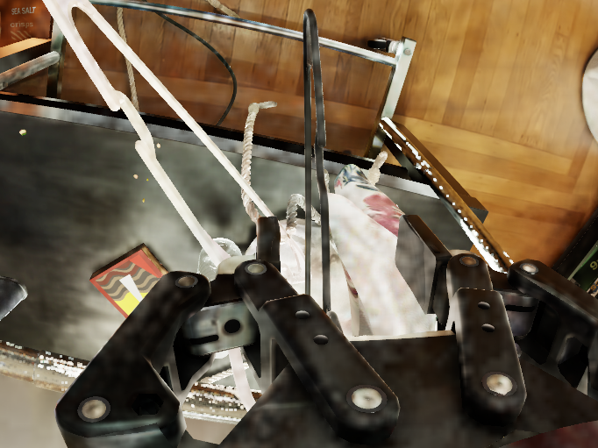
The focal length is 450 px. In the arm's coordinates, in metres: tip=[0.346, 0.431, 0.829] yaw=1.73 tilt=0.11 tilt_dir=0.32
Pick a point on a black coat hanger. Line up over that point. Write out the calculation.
Black coat hanger: at (314, 62)
Going straight down, the gripper lands at: (259, 30)
Gap right in the image ≈ 0.016 m
Gap up in the image ≈ 0.037 m (measured in the arm's xy plane; from this camera angle, the point appears below the landing spot)
Image right, in the arm's axes = (cos(yaw), sin(yaw)) = (cos(1.73), sin(1.73)) = (-0.159, 0.987)
Image up, in the arm's axes = (-sin(yaw), cos(yaw)) = (-0.987, -0.159)
Move = gap right · image right + gap up · image up = 0.016 · (-0.159, 0.987) + 0.037 · (-0.987, -0.159) = (-0.039, 0.010) m
Target = tip + move = (0.346, 0.431) + (-0.039, 0.010) = (0.307, 0.441) m
Length of the move = √((-0.039)² + 0.010²) = 0.040 m
Lined up to begin with (within 0.02 m)? 0.040 ≥ 0.02, so no
